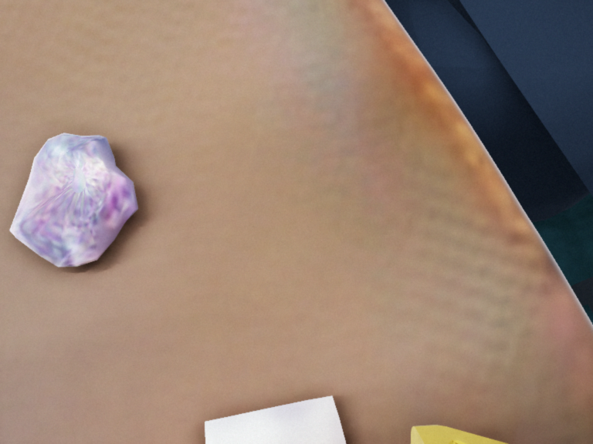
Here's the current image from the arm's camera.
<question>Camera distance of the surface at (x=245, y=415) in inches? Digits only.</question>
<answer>4.3</answer>
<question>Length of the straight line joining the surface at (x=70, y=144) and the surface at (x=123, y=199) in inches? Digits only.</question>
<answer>0.8</answer>
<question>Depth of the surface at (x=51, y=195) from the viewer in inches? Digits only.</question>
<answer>4.8</answer>
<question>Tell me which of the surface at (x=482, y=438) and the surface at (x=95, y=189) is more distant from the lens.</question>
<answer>surface at (x=95, y=189)</answer>
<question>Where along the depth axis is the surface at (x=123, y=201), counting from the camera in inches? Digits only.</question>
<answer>4.9</answer>
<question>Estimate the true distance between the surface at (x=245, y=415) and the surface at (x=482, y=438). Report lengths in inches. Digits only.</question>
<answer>2.0</answer>
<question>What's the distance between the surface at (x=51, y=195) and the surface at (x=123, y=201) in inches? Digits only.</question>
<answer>0.7</answer>
